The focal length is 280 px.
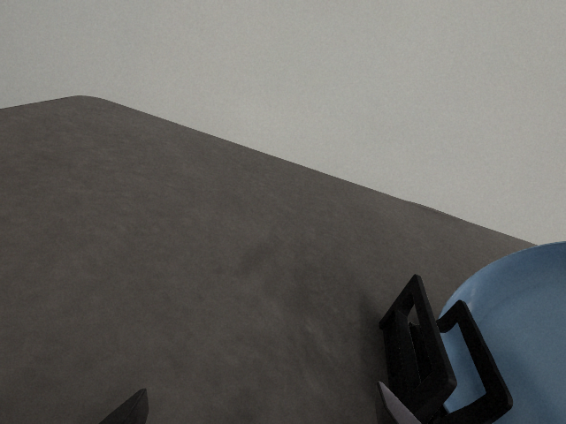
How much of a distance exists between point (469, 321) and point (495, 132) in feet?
2.115

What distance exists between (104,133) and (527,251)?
0.640m

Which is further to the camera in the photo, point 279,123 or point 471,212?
point 471,212

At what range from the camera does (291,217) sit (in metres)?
0.479

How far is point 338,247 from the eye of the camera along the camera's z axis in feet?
1.463

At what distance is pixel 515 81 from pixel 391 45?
304mm

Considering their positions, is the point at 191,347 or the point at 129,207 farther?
the point at 129,207

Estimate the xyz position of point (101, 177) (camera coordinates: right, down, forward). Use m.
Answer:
(-0.252, -0.048, 0.394)

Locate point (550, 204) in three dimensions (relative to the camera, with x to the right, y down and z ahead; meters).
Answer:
(0.752, -0.021, 0.799)

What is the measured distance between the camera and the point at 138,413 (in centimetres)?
10.3

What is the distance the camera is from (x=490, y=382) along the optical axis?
0.700 feet

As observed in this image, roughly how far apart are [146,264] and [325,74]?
0.565m

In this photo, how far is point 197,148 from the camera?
1.976 feet

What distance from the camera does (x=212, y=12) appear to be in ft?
1.950

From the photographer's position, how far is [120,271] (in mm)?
270

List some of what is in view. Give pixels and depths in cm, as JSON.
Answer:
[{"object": "black dish rack", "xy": [408, 374], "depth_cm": 23.4}]

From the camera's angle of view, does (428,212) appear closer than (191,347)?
No

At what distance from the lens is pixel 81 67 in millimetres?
646
